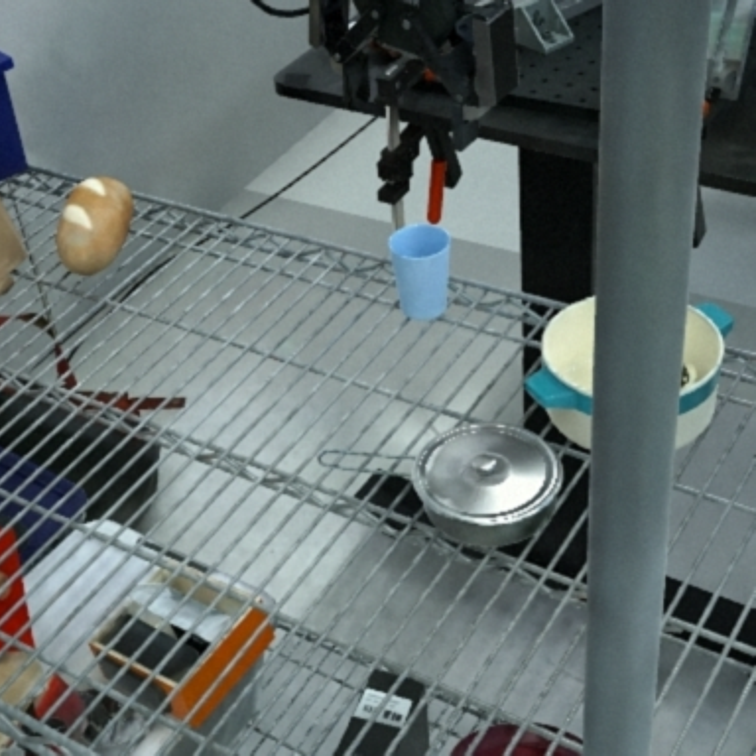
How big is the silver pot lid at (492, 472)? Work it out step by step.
Physical span ≈ 9.8 cm
Endpoints: (411, 472), (558, 472)
Span in the image = 558 - 411 = 147 px
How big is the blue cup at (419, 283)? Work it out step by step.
Physical span ≈ 7.9 cm
Endpoints: (419, 224), (419, 320)
Span in the image = 320 - 224 = 96 px
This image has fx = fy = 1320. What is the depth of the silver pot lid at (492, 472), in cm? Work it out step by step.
Depth = focal length * physical span / span in the image = 1320 * 9.8 / 147 = 88.0 cm
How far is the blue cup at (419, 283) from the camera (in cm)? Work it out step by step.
Depth = focal length * physical span / span in the image = 1320 * 7.9 / 96 = 108.6 cm
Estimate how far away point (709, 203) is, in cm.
244.7
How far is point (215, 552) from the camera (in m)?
1.93
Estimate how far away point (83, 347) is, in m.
2.37
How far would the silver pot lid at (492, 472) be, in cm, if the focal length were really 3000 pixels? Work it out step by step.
Depth = focal length * physical span / span in the image = 3000 * 9.8 / 147 = 200.0 cm
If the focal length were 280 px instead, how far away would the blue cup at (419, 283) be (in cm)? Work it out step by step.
Depth = focal length * physical span / span in the image = 280 * 7.9 / 96 = 23.0 cm
